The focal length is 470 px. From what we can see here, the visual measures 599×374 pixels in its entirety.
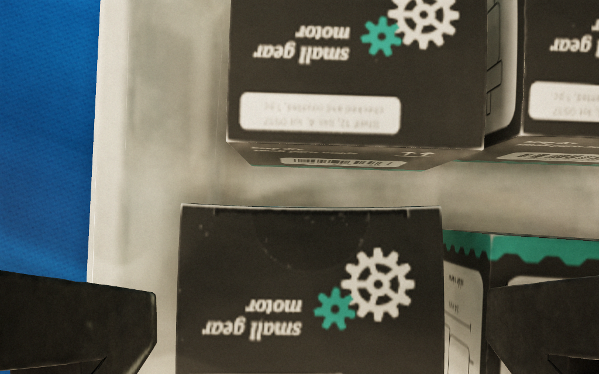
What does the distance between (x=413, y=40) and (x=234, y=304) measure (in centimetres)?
7.0

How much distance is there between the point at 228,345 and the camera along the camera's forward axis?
101 mm

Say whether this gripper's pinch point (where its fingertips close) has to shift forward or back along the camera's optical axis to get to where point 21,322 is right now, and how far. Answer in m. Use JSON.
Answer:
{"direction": "back", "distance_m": 0.040}

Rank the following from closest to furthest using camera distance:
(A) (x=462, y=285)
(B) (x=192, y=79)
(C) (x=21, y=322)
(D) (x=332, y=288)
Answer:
(C) (x=21, y=322) → (D) (x=332, y=288) → (A) (x=462, y=285) → (B) (x=192, y=79)

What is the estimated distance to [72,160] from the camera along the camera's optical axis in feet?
0.538

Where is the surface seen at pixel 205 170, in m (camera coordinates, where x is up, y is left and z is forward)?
(0.005, 0.031, 0.156)

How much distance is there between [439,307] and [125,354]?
2.51 inches

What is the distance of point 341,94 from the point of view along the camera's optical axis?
105 millimetres

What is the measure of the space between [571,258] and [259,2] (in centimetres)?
9.3

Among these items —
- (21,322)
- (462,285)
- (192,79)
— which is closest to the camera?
(21,322)

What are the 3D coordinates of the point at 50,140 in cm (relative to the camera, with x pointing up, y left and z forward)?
(1.6, 8.7, 16.4)

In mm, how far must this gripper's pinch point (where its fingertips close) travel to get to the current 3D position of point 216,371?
26

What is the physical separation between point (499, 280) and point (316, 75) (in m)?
0.064

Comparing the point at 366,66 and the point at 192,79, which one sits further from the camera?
the point at 192,79

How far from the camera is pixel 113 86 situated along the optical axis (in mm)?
122

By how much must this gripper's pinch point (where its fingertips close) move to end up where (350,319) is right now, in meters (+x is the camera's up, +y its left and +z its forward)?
(-0.002, -0.006, 0.005)

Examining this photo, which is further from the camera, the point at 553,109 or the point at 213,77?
the point at 213,77

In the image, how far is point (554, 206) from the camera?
0.522ft

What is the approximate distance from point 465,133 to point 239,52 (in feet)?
0.176

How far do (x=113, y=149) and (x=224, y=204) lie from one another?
0.047m

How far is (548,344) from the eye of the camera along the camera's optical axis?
78mm

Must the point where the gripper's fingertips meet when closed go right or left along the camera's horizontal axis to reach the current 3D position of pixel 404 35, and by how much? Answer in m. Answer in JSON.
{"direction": "right", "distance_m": 0.018}

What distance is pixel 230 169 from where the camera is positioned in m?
0.160

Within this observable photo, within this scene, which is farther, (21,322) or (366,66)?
(366,66)

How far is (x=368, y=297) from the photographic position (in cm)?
10.2

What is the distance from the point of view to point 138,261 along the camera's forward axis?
12.5cm

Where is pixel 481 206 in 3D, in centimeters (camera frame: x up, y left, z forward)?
(-0.7, -6.1, 15.9)
